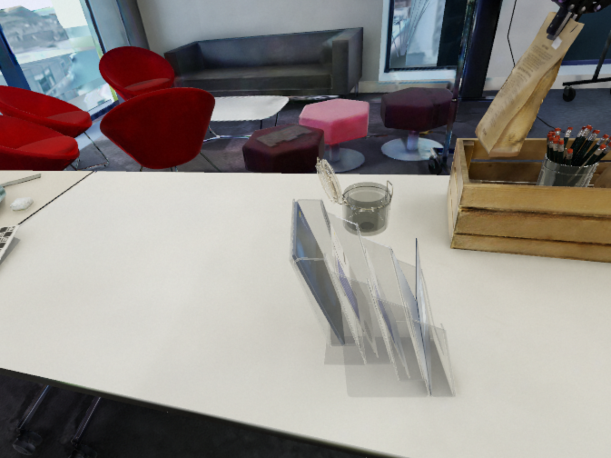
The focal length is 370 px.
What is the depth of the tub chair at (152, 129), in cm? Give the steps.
Physical span ≈ 62.2 cm
Endpoints: (101, 129), (206, 129)
Span in the image = 206 - 101 = 105 px
Distance from the camera = focal length · physical span / span in the image = 370 · 62.2 / 105 = 219.2 cm
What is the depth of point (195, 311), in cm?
67.9
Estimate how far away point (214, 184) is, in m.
1.089
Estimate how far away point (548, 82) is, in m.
0.556
